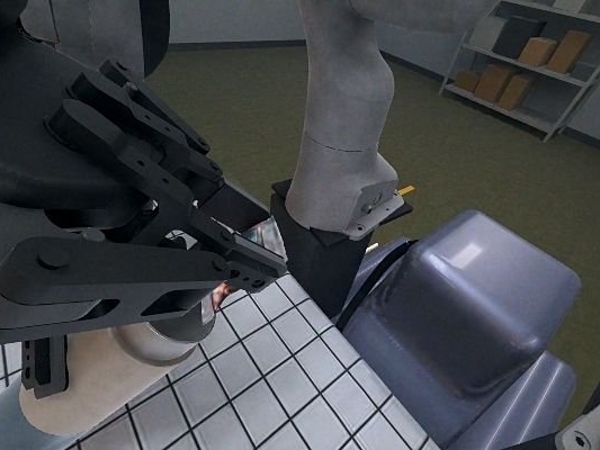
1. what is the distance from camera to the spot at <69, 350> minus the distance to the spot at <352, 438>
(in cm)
-9.8
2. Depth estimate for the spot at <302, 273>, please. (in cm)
52.3
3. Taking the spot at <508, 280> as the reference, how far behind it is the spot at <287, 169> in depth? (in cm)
147.7
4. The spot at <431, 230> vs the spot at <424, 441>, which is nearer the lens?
spot at <424, 441>
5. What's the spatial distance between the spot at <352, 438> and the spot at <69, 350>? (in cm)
24.6
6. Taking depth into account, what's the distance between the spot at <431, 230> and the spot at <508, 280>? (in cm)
128.6
